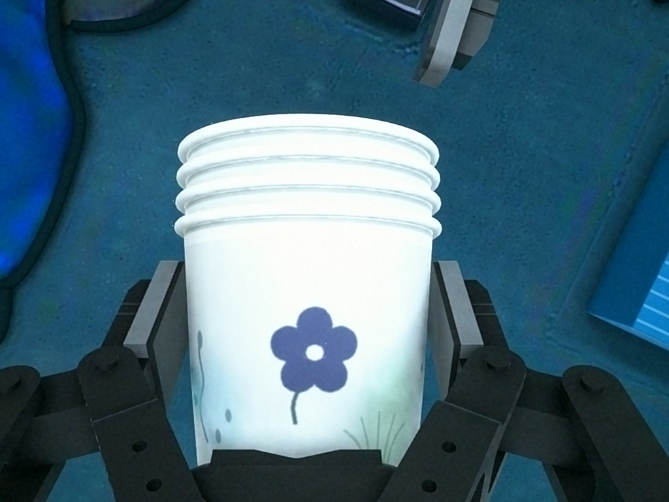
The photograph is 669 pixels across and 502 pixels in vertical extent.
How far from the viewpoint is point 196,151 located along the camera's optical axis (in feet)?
0.51

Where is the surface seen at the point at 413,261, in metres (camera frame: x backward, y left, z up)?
(-0.150, -0.019, -0.002)

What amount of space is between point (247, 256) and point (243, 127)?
29 mm

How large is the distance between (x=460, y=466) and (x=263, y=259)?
61 mm

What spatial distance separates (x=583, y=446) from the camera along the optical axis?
119mm

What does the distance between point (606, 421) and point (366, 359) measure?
5.0 cm

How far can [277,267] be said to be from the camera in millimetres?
138

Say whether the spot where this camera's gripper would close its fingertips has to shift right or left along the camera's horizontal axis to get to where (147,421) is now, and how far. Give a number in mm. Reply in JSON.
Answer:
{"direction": "left", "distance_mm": 26}

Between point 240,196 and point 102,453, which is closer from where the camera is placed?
point 102,453

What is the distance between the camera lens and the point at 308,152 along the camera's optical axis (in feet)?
0.45

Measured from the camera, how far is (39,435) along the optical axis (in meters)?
0.13

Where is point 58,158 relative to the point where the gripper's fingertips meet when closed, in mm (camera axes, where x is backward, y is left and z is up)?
(-181, 150, 63)

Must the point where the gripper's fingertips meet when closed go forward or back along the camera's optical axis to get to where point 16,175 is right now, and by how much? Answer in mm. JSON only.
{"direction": "forward", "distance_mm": 174}

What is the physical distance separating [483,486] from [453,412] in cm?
1.6

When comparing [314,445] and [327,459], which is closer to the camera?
[327,459]

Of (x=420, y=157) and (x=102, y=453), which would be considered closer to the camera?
(x=102, y=453)

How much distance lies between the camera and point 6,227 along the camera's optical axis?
1.167 feet

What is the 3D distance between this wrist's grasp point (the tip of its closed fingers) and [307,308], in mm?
39

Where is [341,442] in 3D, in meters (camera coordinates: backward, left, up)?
(-0.138, -0.002, -0.042)

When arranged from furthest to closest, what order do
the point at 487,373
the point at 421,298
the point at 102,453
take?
1. the point at 421,298
2. the point at 487,373
3. the point at 102,453

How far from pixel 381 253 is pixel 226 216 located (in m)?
0.04

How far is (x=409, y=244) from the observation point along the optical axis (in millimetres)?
149

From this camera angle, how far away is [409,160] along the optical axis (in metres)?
0.15

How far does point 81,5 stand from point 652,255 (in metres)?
0.34

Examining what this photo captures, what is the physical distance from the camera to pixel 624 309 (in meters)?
0.33

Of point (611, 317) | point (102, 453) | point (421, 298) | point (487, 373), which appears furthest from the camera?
point (611, 317)

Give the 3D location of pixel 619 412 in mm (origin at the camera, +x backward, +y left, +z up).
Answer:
(-121, -55, -31)
